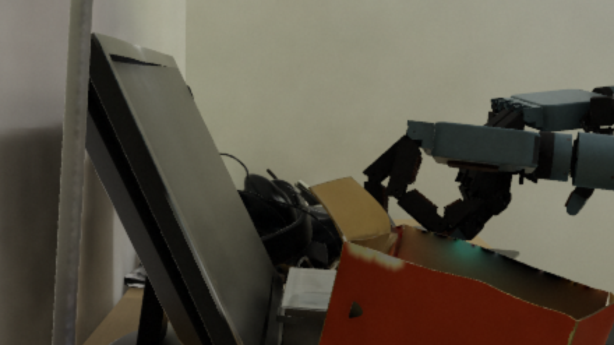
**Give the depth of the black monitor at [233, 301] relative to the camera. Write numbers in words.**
seven hundred eighty-two millimetres

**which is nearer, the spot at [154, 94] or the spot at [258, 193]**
the spot at [154, 94]

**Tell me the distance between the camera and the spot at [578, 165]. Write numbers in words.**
eight hundred fifty-four millimetres

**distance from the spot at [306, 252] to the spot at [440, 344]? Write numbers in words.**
five hundred seventy-nine millimetres

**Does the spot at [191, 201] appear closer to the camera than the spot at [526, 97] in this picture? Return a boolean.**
true

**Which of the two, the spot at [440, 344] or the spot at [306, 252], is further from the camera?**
the spot at [306, 252]

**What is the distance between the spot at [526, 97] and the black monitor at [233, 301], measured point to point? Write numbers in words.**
five hundred sixteen millimetres

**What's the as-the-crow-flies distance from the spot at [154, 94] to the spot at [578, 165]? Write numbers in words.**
three hundred sixty-six millimetres

